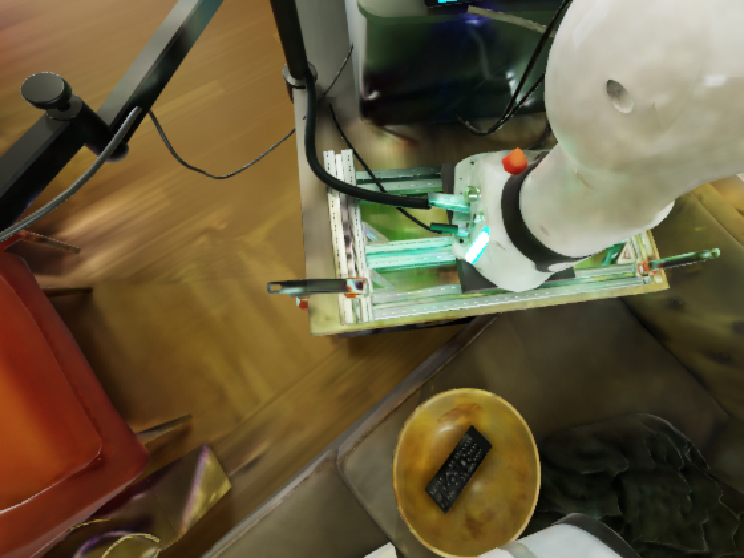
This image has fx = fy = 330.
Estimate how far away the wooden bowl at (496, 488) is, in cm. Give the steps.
Physical size: about 27.9 cm
Edge pixels: (392, 474), (540, 474)
Size in pixels = 540 - 392 = 148 px
Depth = focal length * physical size / size in pixels = 330 * 27.9 / 148 = 62.2 cm
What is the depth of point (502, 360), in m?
0.788
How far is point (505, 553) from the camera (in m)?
0.310
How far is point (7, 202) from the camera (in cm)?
22.7
